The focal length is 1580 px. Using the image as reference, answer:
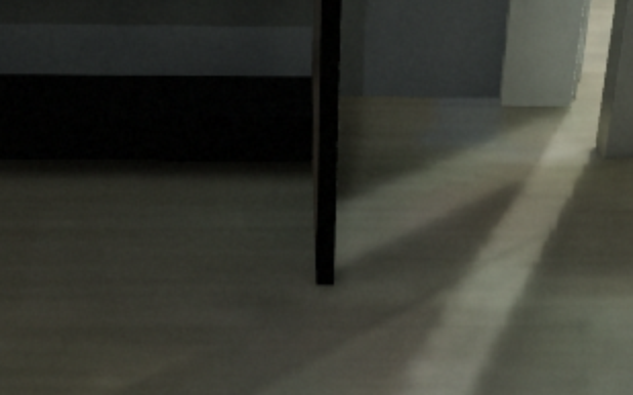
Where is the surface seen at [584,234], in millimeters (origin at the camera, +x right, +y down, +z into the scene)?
(277, 38, 1623)

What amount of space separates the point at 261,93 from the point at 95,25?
0.218m

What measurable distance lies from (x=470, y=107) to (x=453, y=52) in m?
0.069

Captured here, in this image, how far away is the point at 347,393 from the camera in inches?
56.66

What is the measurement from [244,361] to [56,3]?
0.501 metres

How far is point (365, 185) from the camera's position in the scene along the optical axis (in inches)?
66.33

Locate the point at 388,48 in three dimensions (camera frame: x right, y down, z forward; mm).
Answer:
(81, -169, 1775)

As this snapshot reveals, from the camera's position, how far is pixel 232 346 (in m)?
1.487

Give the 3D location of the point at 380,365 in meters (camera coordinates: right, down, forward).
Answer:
(0.059, 0.156, 1.469)

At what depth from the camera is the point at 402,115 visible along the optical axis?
1.788 meters

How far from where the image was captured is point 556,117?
178.8cm

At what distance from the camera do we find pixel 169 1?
1.734 m

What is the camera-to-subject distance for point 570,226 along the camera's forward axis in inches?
64.29

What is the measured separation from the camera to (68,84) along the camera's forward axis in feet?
5.516

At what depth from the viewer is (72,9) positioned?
173.9cm
